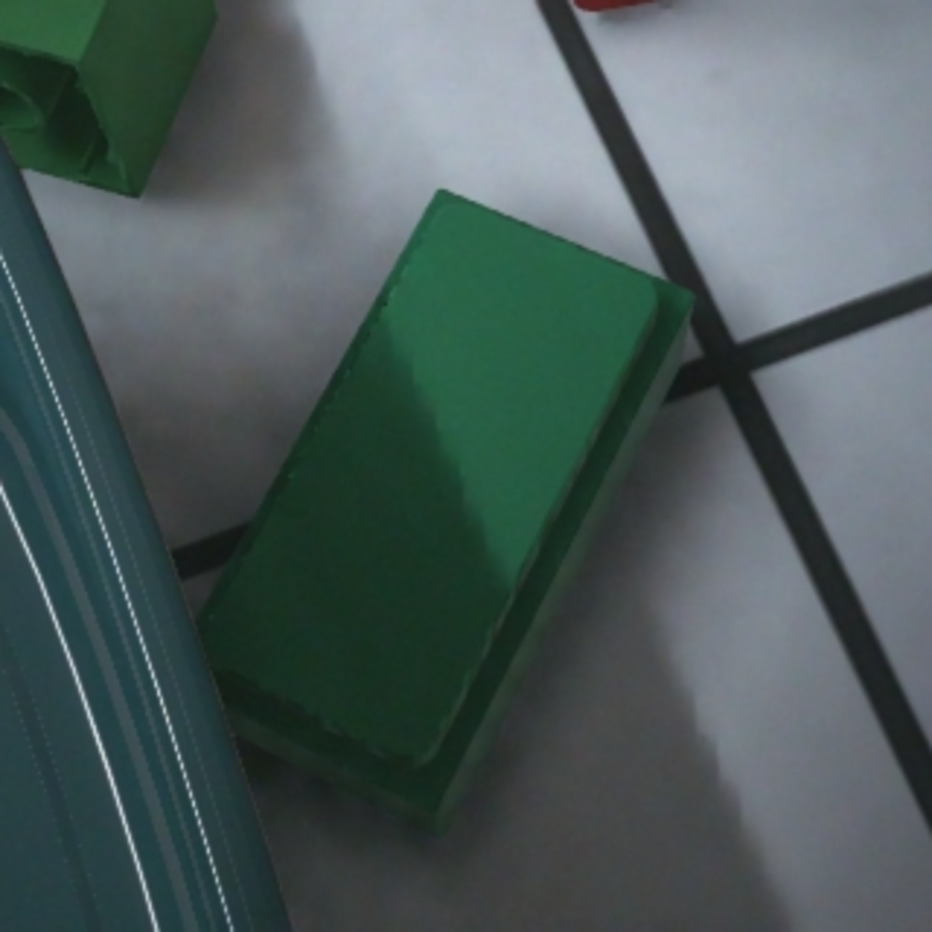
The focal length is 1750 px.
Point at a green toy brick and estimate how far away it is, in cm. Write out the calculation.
Location: (415, 618)
Edge pixels: (300, 768), (564, 239)
Apparent span = √((564 - 300)² + (768 - 239)²) = 591 px
Actual span ≈ 6.3 cm
Distance = focal length · actual span / apparent span = 1750 · 6.3 / 591 = 18.7 cm
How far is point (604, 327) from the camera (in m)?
0.186
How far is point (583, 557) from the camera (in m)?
0.201
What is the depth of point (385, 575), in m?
0.179
